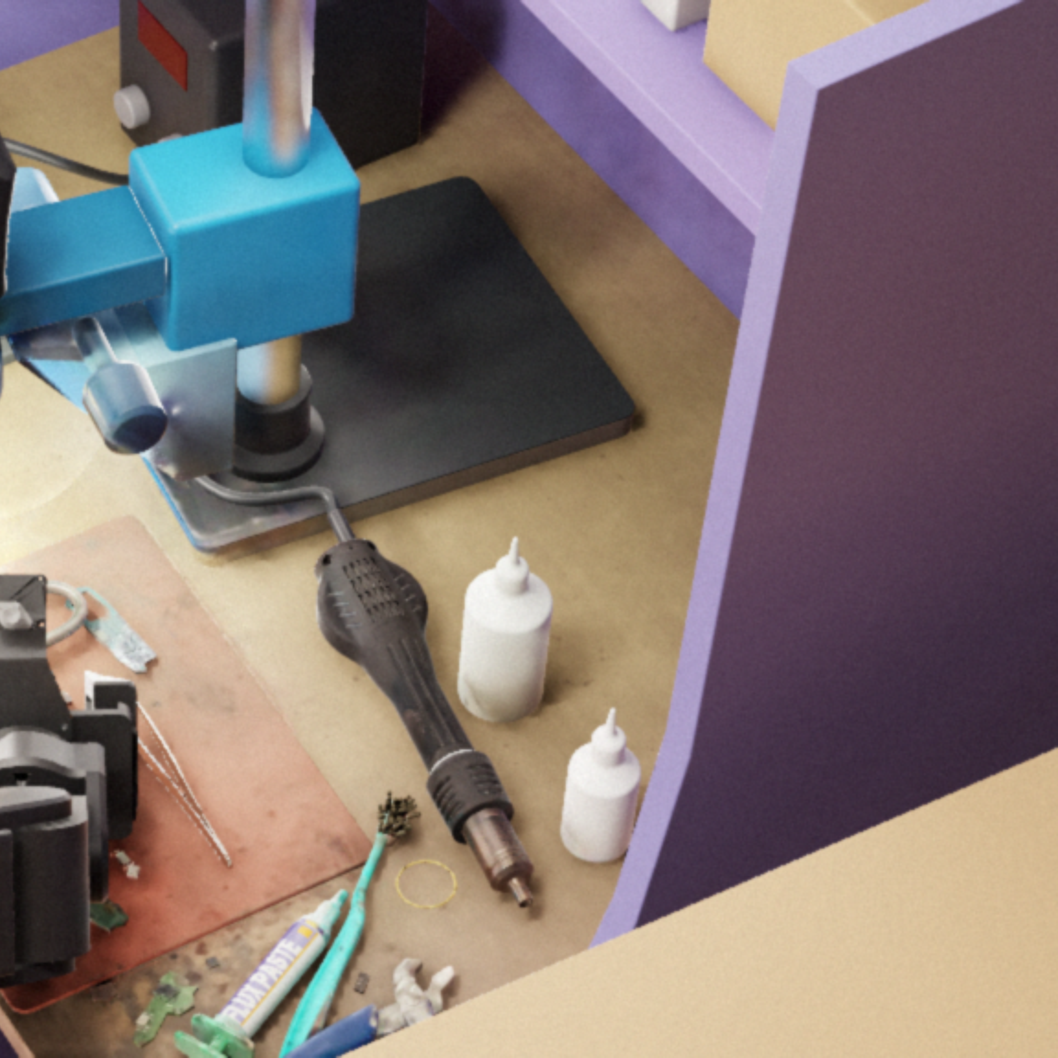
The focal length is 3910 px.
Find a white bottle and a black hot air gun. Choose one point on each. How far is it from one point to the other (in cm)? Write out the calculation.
White bottle: at (513, 643), depth: about 186.8 cm
Black hot air gun: at (390, 627), depth: about 190.9 cm
Gap in the image plane: about 5.8 cm
Depth gap = 190.9 - 186.8 = 4.1 cm
Total distance = sqrt(gap in the image plane^2 + depth gap^2) = sqrt(5.8^2 + 4.1^2) = 7.1 cm
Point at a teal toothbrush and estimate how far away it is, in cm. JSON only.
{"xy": [305, 1022], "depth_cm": 178.1}
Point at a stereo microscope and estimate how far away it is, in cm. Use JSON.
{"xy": [360, 355], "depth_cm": 205.9}
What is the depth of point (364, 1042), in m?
1.771
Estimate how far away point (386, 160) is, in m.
2.186
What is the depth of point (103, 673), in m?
1.927
